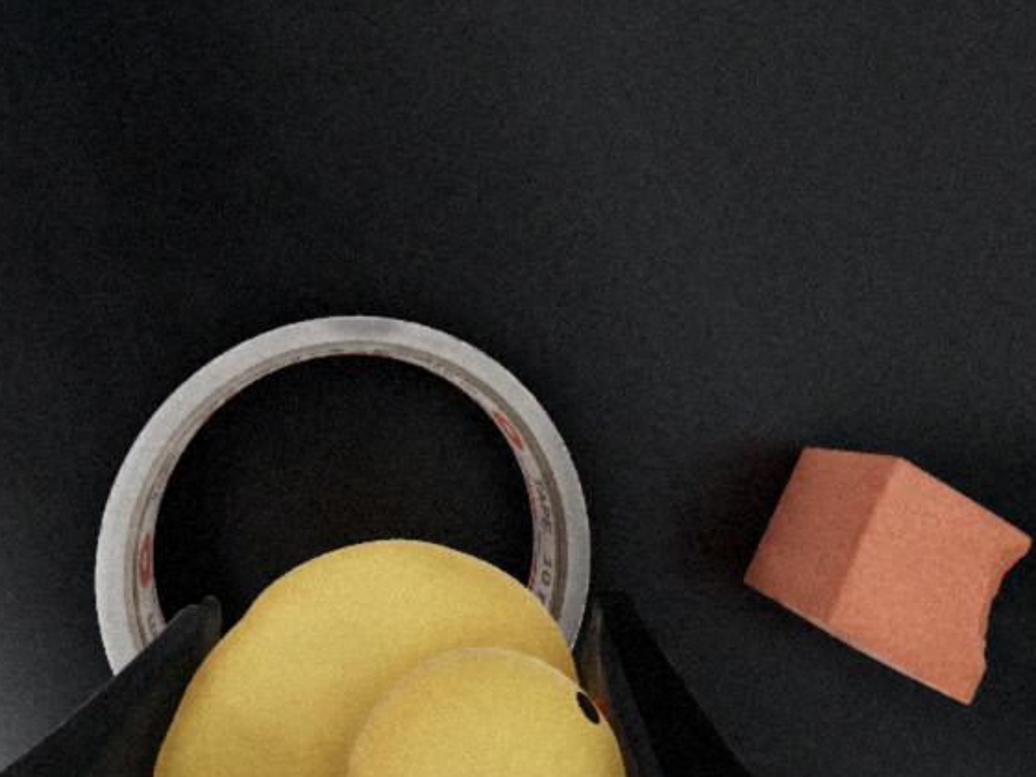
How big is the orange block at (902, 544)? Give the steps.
Real size ~ 3.9 cm
Edges: (851, 647), (935, 478)
Apparent size = sqrt((935 - 851)**2 + (647 - 478)**2) = 189 px
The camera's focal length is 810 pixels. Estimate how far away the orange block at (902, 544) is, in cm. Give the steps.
Depth = focal length * real size / apparent size = 810 * 3.9 / 189 = 16.7 cm
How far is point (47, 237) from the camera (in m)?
0.157
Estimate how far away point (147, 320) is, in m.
0.160
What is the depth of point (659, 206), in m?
0.185
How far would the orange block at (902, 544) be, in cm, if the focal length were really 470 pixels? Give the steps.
Depth = focal length * real size / apparent size = 470 * 3.9 / 189 = 9.7 cm
